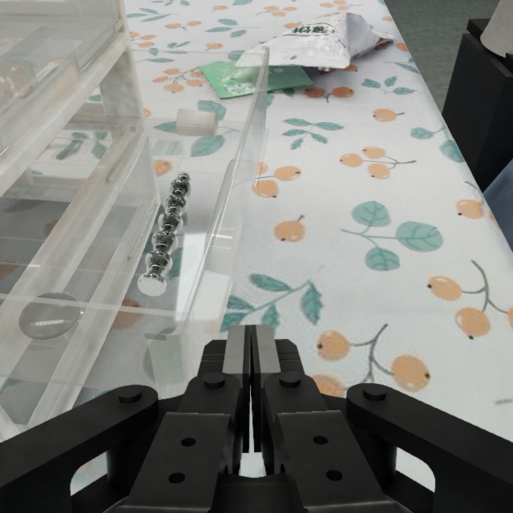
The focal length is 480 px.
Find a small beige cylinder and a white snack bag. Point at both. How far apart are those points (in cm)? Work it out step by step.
Small beige cylinder: at (192, 123), depth ≈ 28.9 cm
White snack bag: at (298, 44), depth ≈ 50.3 cm
Offset across the image ≈ 16.2 cm
Depth offset = 50.3 − 28.9 = 21.4 cm
Distance = √(offset across the image² + depth offset²) = √(16.2² + 21.4²) = 26.8 cm
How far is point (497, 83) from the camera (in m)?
0.560
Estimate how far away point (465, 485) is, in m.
0.085
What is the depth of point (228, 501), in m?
0.076
